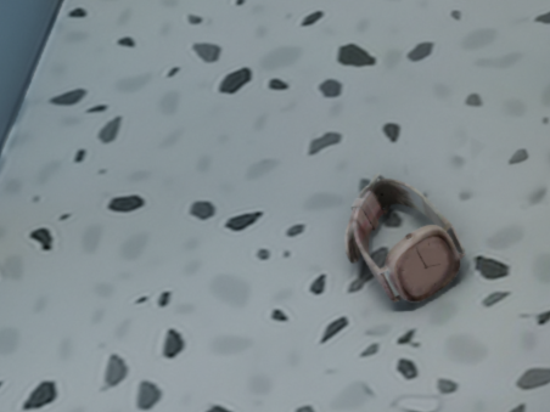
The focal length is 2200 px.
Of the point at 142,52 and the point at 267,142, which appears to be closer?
the point at 267,142

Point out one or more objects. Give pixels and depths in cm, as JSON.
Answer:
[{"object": "pink wristwatch", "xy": [414, 263], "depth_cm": 101.1}]

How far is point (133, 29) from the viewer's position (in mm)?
1234

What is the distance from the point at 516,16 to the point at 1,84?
0.919 feet

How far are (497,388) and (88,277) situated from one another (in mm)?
234

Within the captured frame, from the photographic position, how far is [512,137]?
3.559 feet

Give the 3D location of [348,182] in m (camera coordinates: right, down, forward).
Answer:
(0.037, -0.011, 1.096)

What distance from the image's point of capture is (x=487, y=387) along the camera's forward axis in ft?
3.21

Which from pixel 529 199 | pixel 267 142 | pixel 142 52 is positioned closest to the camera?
pixel 529 199

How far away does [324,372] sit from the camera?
1011 millimetres

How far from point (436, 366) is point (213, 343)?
0.11 m

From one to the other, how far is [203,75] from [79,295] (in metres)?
0.16

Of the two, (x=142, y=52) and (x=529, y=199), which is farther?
(x=142, y=52)

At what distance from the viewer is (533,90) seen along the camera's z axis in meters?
1.10

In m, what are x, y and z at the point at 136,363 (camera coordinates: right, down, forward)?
(-0.066, 0.076, 1.049)

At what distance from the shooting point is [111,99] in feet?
3.92

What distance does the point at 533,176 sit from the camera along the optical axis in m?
1.06

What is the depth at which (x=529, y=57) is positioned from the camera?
1.12m
